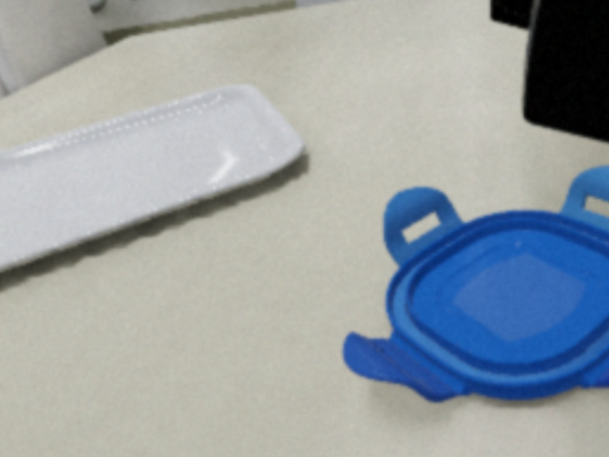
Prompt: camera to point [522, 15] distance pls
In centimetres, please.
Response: around 18.2cm

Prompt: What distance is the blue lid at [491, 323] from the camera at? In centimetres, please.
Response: around 16.4cm

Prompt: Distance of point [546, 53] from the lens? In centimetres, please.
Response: around 8.9cm

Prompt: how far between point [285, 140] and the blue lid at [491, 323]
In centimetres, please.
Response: around 19.7cm

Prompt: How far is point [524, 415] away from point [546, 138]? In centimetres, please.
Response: around 17.4cm

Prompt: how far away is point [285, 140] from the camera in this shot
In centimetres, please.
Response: around 33.1cm

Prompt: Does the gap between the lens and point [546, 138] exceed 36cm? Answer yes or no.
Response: no

